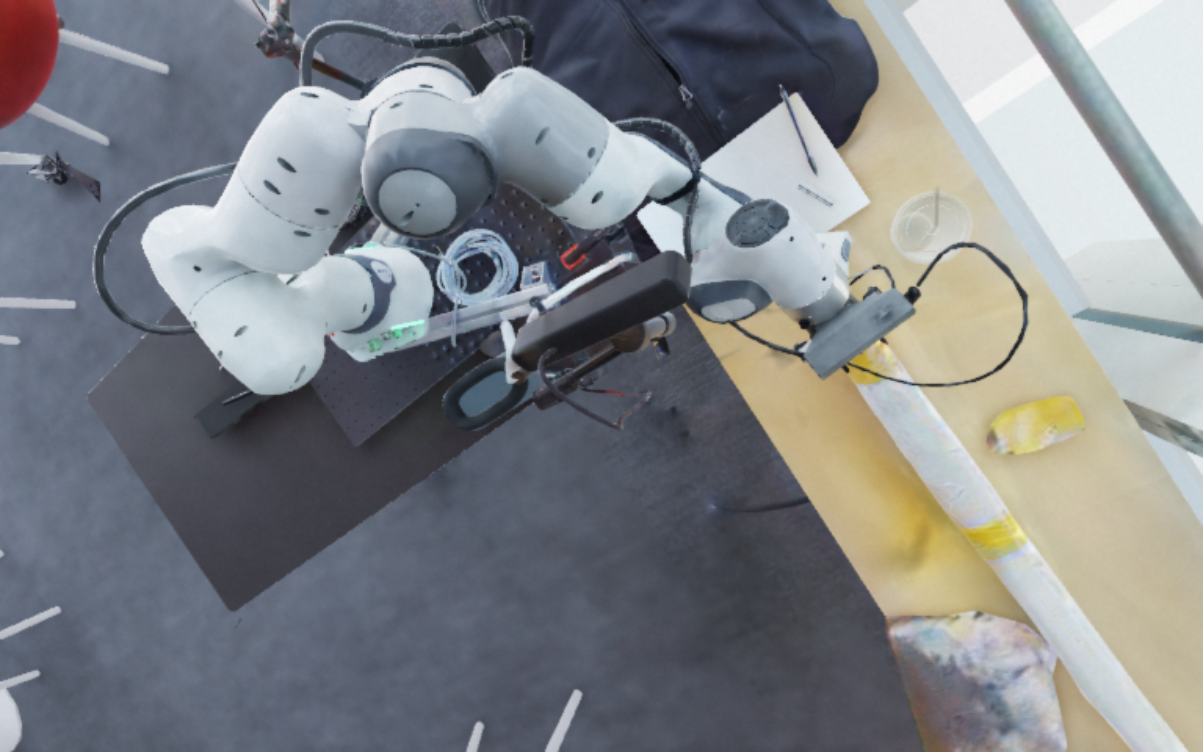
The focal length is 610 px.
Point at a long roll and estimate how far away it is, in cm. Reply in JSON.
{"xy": [973, 502], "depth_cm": 89.9}
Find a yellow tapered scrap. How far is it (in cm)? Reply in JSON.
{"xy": [1047, 430], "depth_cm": 89.6}
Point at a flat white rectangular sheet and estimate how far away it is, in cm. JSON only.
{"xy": [782, 155], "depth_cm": 93.0}
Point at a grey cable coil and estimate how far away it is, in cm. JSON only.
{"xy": [455, 295], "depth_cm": 105.2}
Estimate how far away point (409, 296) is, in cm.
99.0
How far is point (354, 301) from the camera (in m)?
0.87
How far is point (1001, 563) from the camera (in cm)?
90.8
